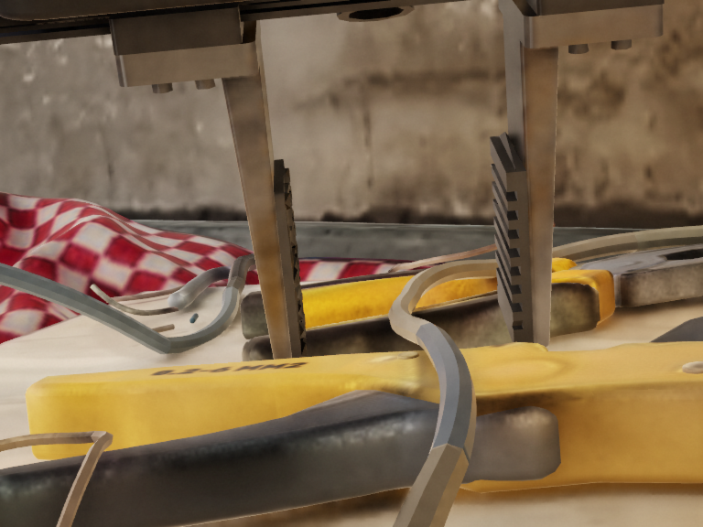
point <513, 190> / the blue-grey cable located at <214, 329> distance (cm): 14.7
the blue-grey cable located at <214, 329> z-depth (cm): 40.9
point <21, 376> range from camera (cm): 38.7
point <0, 283> camera range (cm): 34.8
